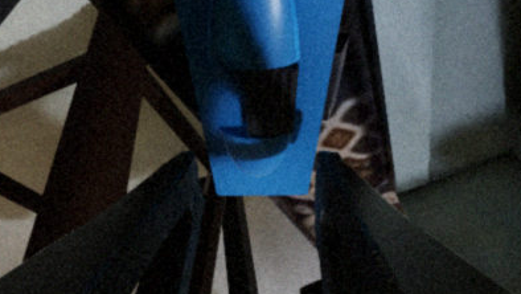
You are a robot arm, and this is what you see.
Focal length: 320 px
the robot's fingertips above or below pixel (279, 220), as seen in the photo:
above
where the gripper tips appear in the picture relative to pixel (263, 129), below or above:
below
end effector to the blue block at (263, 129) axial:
9 mm
